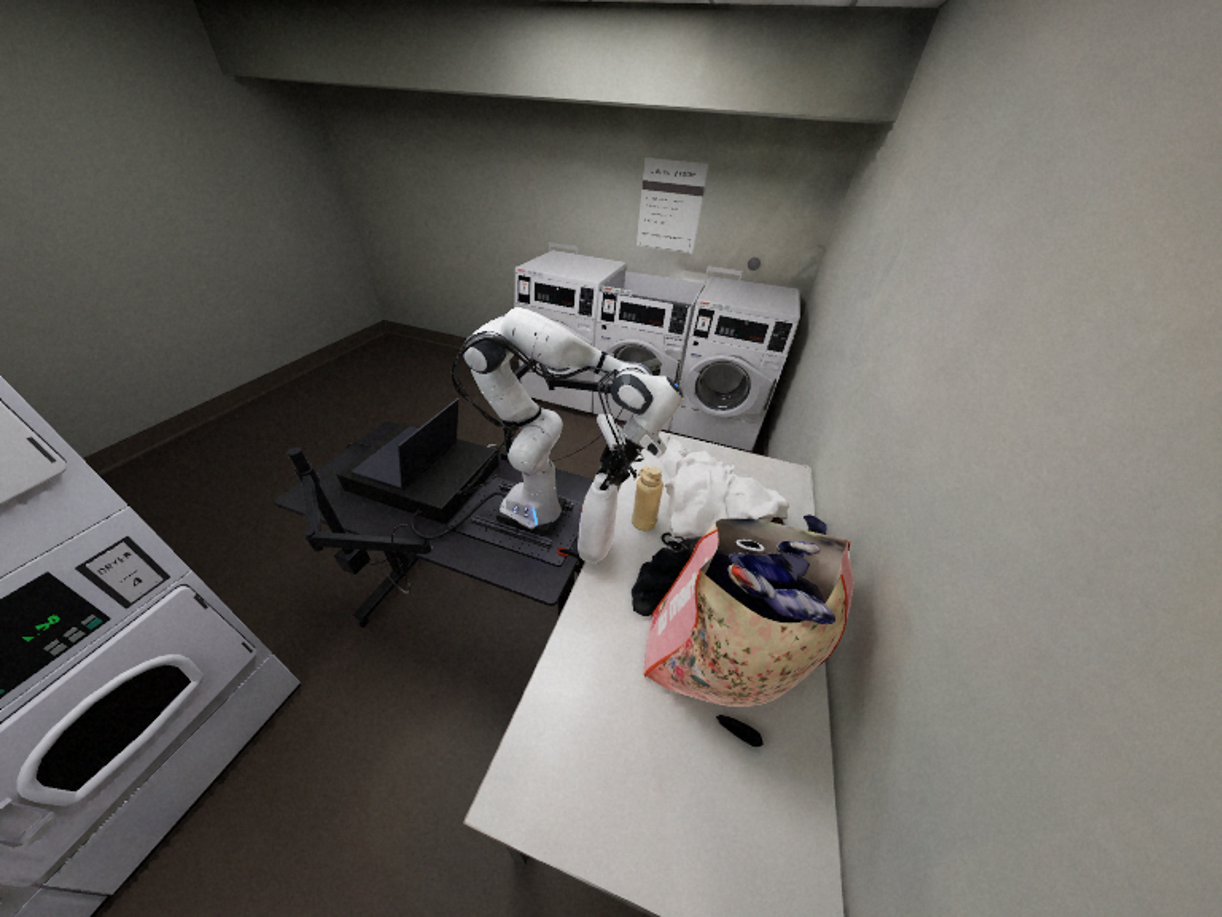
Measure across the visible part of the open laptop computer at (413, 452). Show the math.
Actual size ≈ 38.4 cm
Endpoints: (375, 482), (457, 418)
Size in the image = √((457 − 375)² + (482 − 418)²) = 104 px
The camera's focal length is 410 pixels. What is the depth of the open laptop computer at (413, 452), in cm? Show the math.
Distance = focal length × actual size ÷ size in the image = 410 × 38.4 ÷ 104 = 151.4 cm
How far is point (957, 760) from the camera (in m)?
0.62
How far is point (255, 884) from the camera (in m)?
1.38
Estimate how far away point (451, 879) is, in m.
1.42
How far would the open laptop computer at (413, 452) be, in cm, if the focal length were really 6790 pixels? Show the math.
Distance = focal length × actual size ÷ size in the image = 6790 × 38.4 ÷ 104 = 2507.1 cm
